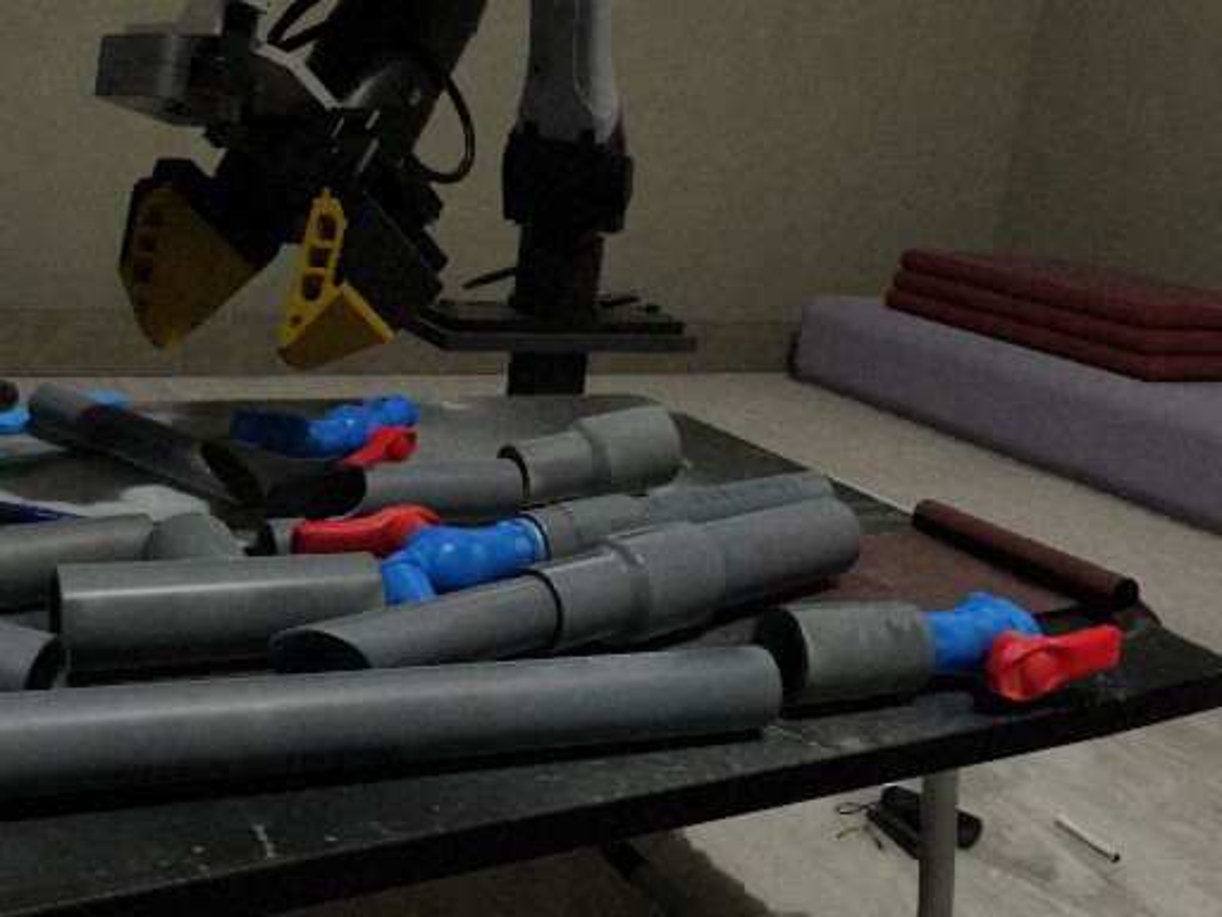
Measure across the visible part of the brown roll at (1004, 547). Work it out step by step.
Physical span ≈ 11.4 cm
Edge pixels: (914, 509), (1136, 604)
Span in pixels = √((1136 − 914)² + (604 − 509)²) = 241 px
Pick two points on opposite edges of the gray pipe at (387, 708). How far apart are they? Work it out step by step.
Physical span ≈ 2.6 cm
Edge pixels: (384, 668), (393, 761)
Span in pixels = √((393 − 384)² + (761 − 668)²) = 93 px
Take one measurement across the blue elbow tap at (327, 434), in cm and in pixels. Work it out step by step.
Physical span ≈ 8.3 cm
Edge pixels: (238, 443), (412, 427)
Span in pixels = √((412 − 238)² + (443 − 427)²) = 175 px
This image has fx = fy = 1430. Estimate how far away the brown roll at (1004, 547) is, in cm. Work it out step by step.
Depth = focal length × physical span ÷ span in pixels = 1430 × 11.4 ÷ 241 = 67.6 cm
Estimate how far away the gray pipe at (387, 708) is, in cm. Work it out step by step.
Depth = focal length × physical span ÷ span in pixels = 1430 × 2.6 ÷ 93 = 40.0 cm
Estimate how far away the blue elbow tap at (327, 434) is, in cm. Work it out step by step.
Depth = focal length × physical span ÷ span in pixels = 1430 × 8.3 ÷ 175 = 67.8 cm
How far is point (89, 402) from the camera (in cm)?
66.8
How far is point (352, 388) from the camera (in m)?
2.07
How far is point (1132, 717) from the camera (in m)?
0.54
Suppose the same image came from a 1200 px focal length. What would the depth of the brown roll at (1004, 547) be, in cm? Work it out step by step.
Depth = focal length × physical span ÷ span in pixels = 1200 × 11.4 ÷ 241 = 56.8 cm
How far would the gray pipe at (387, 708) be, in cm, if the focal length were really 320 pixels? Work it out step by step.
Depth = focal length × physical span ÷ span in pixels = 320 × 2.6 ÷ 93 = 8.9 cm
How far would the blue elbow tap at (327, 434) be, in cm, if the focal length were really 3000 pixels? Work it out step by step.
Depth = focal length × physical span ÷ span in pixels = 3000 × 8.3 ÷ 175 = 142.3 cm
